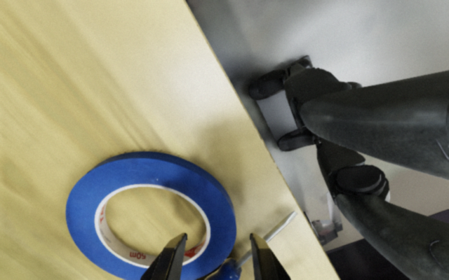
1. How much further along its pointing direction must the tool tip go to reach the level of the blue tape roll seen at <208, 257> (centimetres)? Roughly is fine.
1 centimeter
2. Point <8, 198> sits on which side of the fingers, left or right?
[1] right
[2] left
2
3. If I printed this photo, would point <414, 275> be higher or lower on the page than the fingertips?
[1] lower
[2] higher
1
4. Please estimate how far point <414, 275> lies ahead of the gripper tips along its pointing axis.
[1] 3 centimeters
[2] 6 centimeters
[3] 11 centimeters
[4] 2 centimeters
3
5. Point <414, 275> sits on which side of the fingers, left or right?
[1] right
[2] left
1
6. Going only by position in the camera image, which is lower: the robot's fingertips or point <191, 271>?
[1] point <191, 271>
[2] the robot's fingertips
1
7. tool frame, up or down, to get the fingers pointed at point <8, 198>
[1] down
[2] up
2
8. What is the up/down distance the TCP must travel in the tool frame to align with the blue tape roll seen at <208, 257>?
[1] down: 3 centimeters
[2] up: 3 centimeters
1
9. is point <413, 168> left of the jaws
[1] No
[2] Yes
1
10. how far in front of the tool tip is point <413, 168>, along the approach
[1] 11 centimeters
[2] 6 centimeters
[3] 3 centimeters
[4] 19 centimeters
2
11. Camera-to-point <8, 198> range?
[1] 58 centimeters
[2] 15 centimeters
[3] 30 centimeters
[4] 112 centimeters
2
